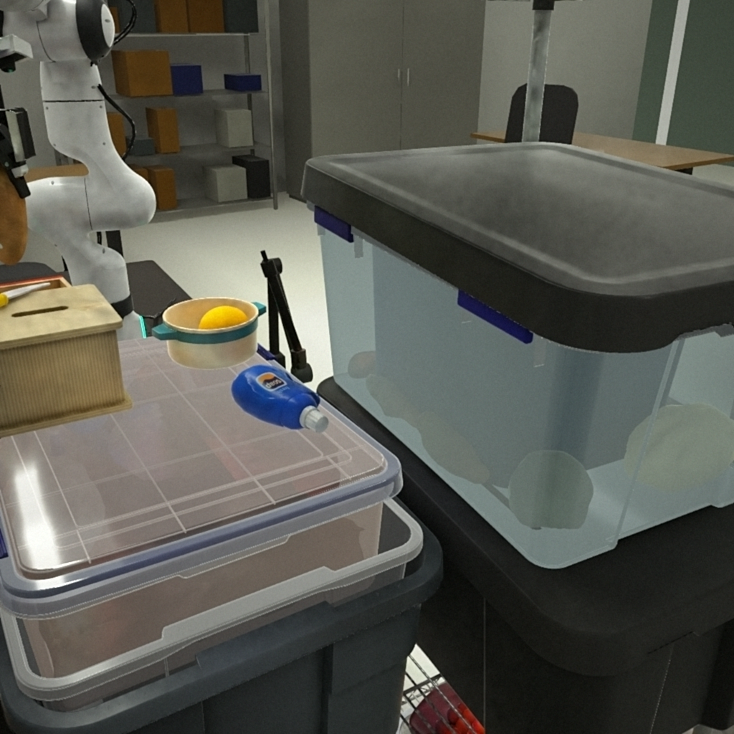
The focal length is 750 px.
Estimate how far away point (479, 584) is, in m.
0.733
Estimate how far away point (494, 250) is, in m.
0.614
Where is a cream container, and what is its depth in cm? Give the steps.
Position in the image: (216, 348)
Opposite edges: (151, 333), (257, 333)
Size in the image = 257 - 151 = 106 px
Real size ~ 13.4 cm
Distance from the camera = focal length * real size / size in the image = 750 * 13.4 / 106 = 94.8 cm
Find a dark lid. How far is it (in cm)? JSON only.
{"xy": [464, 221], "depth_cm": 70.2}
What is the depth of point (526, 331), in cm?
58.8
